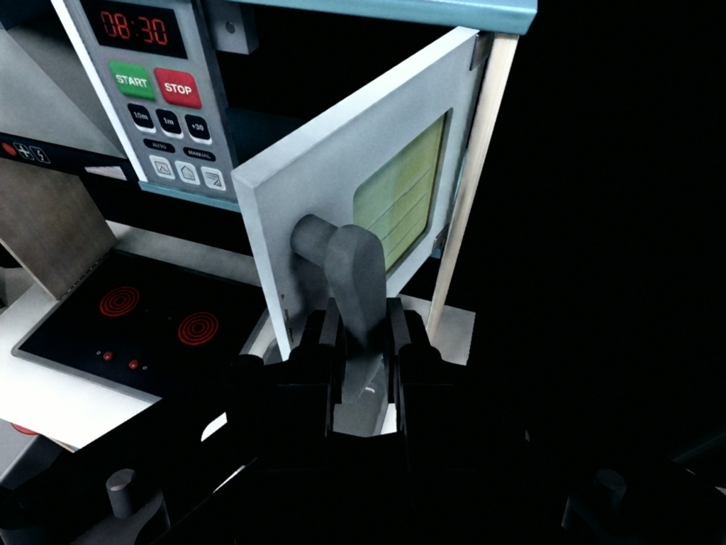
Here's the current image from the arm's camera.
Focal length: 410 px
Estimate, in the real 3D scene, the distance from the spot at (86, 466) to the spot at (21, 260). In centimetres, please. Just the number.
55.4
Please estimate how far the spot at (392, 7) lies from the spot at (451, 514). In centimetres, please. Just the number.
18.5
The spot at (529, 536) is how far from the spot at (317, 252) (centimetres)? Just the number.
8.2
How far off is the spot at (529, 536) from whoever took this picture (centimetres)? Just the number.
6.6
